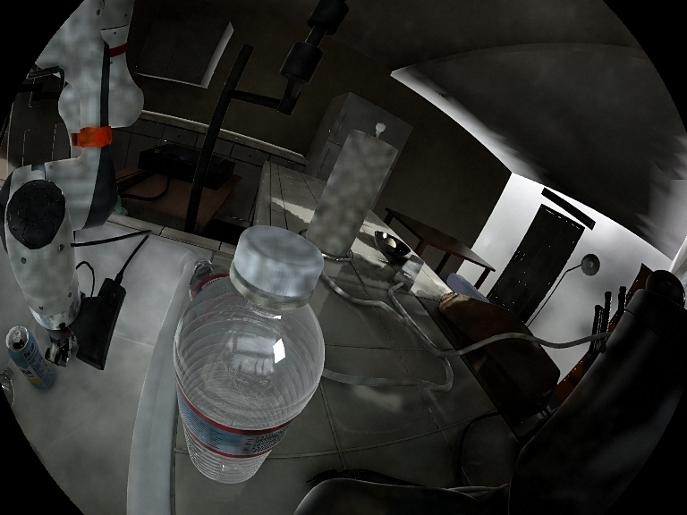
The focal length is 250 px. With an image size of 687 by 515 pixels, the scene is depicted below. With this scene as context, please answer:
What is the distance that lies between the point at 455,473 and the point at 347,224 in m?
0.50

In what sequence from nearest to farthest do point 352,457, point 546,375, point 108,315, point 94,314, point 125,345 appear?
point 352,457
point 94,314
point 108,315
point 546,375
point 125,345

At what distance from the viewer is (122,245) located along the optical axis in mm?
308

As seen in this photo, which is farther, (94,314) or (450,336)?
(450,336)

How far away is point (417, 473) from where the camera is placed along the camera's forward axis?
191 mm

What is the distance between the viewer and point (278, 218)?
665 mm

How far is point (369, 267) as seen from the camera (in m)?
0.64

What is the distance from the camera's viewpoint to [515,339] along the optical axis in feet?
1.34

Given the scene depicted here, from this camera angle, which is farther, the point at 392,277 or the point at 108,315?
the point at 392,277

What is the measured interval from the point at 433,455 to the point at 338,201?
0.49 metres

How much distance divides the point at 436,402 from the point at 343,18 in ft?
1.57

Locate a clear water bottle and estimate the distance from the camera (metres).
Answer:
(227,370), 0.064 metres

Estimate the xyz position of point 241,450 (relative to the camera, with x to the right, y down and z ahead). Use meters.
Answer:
(-0.045, 0.086, 0.083)

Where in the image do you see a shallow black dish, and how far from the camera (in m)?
[393, 251], 0.764 m

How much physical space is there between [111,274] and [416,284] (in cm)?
71.5

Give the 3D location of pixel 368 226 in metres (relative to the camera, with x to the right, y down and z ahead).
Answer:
(0.103, -0.125, 1.013)

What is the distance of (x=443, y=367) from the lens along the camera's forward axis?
38.2 centimetres

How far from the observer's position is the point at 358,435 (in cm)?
21.8

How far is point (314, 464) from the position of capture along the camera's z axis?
0.17 meters
